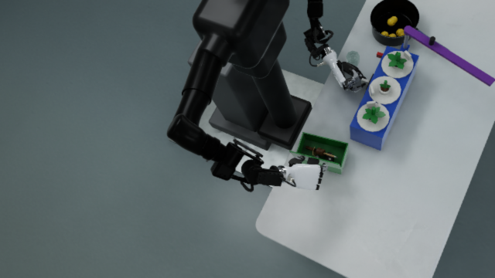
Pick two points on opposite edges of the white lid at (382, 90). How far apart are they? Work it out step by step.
Physical size ≈ 10.9 cm
Opposite edges: (369, 90), (401, 90)
Apparent size = 401 - 369 = 32 px
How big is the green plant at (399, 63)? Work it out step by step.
Physical size ≈ 10.6 cm
Opposite edges: (381, 65), (413, 63)
Apparent size = √((413 - 381)² + (65 - 63)²) = 32 px
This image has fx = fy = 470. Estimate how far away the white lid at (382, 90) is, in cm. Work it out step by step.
Depth = focal length × physical size / apparent size = 470 × 10.9 / 32 = 160.1 cm
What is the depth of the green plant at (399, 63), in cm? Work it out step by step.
Depth = focal length × physical size / apparent size = 470 × 10.6 / 32 = 155.7 cm
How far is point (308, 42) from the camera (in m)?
1.765
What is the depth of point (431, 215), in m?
1.561
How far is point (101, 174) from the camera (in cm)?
272.4
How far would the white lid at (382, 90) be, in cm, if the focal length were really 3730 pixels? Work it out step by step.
Depth = focal length × physical size / apparent size = 3730 × 10.9 / 32 = 1270.5 cm
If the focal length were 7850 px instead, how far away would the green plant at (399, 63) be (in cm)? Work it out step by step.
Depth = focal length × physical size / apparent size = 7850 × 10.6 / 32 = 2600.3 cm
